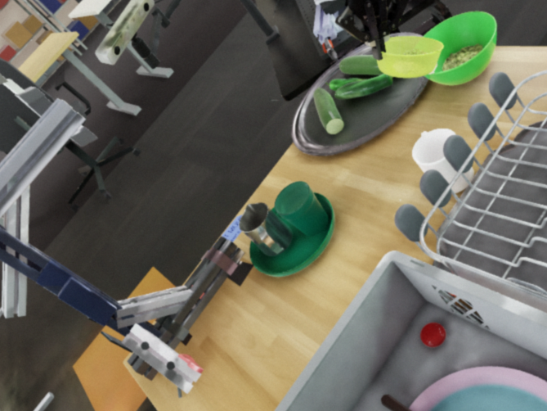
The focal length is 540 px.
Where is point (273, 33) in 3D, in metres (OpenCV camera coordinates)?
(0.000, -0.516, 1.602)

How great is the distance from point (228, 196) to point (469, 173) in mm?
1909

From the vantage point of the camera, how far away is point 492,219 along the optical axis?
2.506 ft

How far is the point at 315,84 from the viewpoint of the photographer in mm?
1289

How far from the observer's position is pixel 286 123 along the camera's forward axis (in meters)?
2.77

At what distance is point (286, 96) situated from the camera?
53.50 inches

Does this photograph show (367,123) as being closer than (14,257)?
No

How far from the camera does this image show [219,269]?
41.33 inches

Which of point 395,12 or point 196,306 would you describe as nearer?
point 395,12

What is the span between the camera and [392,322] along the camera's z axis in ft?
2.40

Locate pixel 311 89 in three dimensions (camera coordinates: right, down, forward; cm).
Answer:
(9.2, -27.8, 128.5)

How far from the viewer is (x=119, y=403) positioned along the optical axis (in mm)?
2223

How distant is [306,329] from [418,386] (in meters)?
0.22

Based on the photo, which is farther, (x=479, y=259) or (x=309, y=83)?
(x=309, y=83)

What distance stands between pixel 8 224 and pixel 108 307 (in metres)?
0.22

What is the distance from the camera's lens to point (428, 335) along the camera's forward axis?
0.71m

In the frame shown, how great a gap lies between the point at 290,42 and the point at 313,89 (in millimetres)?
305
